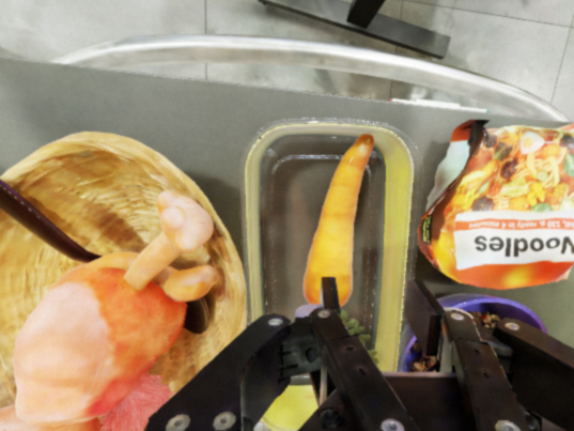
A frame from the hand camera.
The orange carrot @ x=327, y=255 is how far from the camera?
9.0 in
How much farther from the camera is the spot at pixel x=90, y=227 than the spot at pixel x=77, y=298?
2.6 in
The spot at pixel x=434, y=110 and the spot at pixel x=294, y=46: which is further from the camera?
the spot at pixel x=294, y=46
